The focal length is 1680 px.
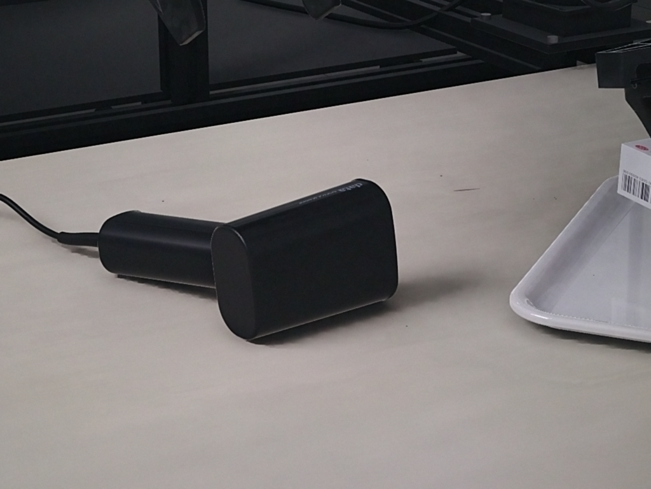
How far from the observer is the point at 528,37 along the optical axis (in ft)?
4.542

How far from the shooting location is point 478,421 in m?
0.788

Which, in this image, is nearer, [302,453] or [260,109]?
[302,453]

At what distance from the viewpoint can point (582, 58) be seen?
1459 mm

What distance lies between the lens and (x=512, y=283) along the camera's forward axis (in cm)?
94.9

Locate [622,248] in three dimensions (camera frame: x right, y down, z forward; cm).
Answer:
(17.5, 0.2, 99.1)

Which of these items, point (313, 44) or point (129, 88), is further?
point (313, 44)

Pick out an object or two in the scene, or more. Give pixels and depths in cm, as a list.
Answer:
- black cable (349, 20): 156.7 cm

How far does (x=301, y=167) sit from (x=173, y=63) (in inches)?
8.89

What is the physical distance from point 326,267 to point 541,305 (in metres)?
0.121

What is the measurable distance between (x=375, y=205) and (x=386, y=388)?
0.377ft

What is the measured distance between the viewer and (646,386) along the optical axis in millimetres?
823

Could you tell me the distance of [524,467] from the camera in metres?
0.746

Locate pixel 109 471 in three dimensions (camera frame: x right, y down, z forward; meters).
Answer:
(-0.096, 0.101, 0.743)

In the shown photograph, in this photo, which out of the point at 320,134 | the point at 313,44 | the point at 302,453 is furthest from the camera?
the point at 313,44

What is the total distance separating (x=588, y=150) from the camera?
118.2 cm

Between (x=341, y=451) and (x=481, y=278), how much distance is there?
0.225m

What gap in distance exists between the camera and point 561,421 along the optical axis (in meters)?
0.789
